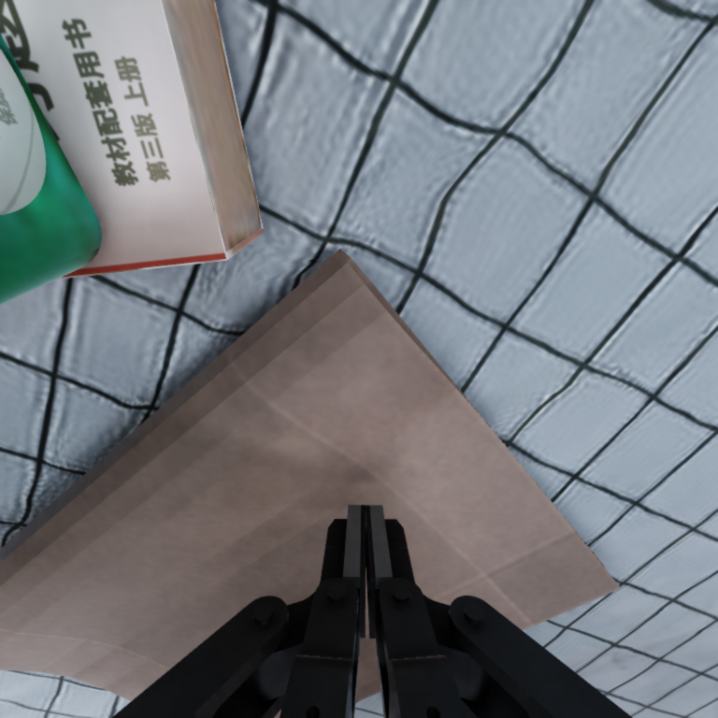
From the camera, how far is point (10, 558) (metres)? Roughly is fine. 0.15 metres.
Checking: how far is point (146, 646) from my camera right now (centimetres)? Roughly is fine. 21 centimetres.
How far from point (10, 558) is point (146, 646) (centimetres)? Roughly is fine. 10 centimetres.
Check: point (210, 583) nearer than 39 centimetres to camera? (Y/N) Y.
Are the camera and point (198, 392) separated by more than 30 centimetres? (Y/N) N.
